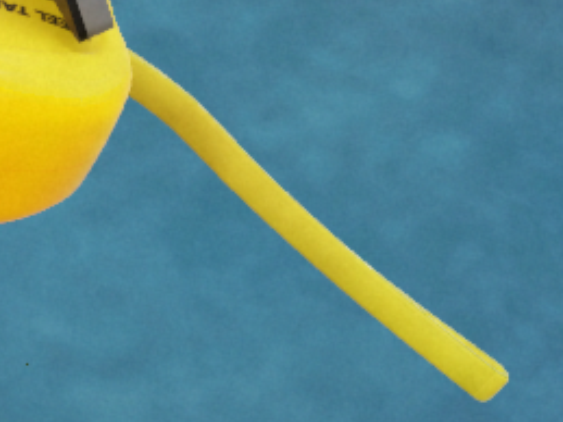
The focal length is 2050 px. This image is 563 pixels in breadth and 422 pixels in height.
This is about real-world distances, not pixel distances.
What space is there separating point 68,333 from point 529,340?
12.3cm

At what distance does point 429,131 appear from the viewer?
2.009 feet

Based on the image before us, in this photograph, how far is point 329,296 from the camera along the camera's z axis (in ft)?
1.839

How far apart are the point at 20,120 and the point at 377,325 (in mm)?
229

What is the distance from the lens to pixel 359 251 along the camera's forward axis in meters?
0.574

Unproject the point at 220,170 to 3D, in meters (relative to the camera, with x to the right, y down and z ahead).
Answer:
(-0.012, -0.008, 0.421)

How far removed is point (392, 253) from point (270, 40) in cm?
10.1

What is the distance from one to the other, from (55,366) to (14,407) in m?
0.017

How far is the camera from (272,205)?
0.424 m

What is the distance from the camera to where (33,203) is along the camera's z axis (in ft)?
1.164

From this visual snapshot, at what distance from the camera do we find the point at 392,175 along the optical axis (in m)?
0.598

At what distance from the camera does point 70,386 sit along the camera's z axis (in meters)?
0.534

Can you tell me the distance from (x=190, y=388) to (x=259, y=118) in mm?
110

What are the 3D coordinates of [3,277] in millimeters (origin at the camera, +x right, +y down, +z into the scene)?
(-76, 18, 562)

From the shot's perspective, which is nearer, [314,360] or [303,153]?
[314,360]

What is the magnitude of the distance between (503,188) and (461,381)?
17.5cm

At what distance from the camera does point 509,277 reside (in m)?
0.568

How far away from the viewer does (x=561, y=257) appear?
574mm

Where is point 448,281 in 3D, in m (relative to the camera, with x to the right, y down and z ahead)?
(0.046, 0.019, 0.566)

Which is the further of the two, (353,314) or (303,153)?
(303,153)
